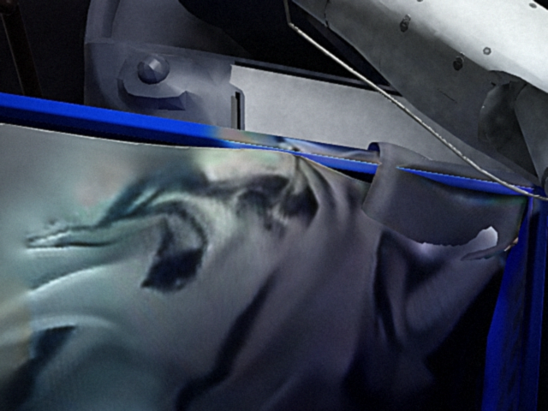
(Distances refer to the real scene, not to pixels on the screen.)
distance between pixel (340, 405) and pixel (255, 202): 0.22 meters
3D distance between pixel (62, 386) and pixel (440, 132): 0.63 meters
estimated depth of pixel (62, 386): 1.12 meters
camera distance pixel (102, 92) minus pixel (51, 137): 0.32 meters
range to pixel (265, 223): 1.23 meters
